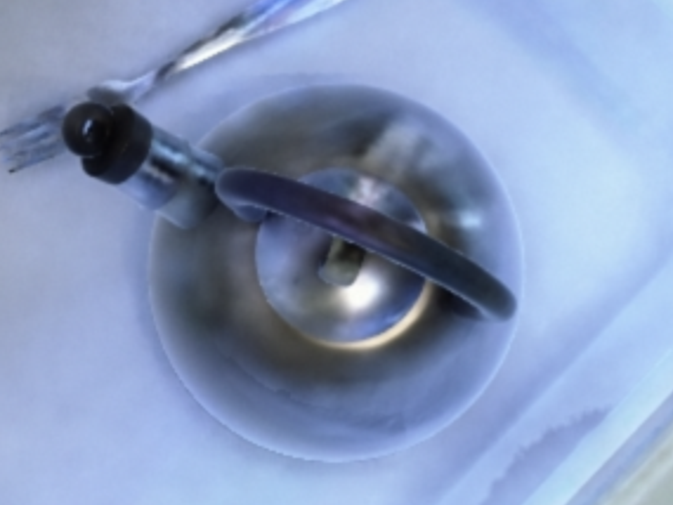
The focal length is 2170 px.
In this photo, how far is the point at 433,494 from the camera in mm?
1118

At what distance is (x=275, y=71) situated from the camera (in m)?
1.148

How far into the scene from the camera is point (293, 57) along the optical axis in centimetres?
114.9

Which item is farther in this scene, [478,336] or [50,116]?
[50,116]

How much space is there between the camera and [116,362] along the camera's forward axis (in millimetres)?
1131

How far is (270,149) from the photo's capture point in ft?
3.338

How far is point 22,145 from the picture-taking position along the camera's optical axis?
1138 mm

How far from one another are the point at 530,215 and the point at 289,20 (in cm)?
16.4

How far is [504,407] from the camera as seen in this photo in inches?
44.47

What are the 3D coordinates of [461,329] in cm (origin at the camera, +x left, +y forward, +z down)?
(-5.8, 101.7, 3.6)

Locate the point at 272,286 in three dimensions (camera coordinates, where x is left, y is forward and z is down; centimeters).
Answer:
(2.9, 99.9, 1.6)

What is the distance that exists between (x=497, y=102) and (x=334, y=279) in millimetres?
218

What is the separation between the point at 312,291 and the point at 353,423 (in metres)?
0.072

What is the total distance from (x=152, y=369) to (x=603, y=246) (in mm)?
246

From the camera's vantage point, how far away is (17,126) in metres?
1.123

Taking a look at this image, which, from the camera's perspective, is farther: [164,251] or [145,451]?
[145,451]
